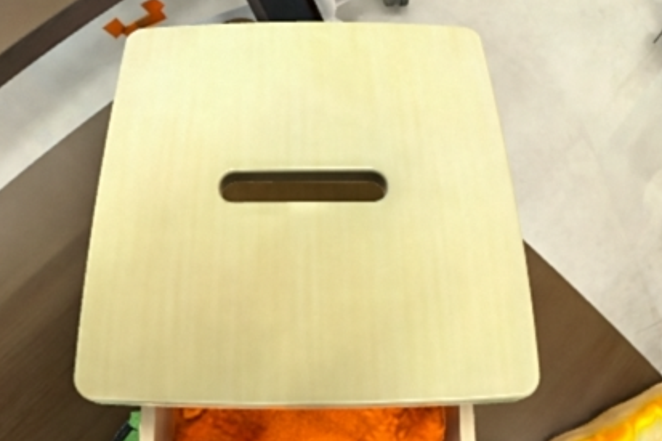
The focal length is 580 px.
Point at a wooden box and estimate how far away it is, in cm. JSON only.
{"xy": [343, 215], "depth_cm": 19.2}
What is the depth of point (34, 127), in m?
1.194
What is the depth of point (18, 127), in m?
1.196
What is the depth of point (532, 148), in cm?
114.6
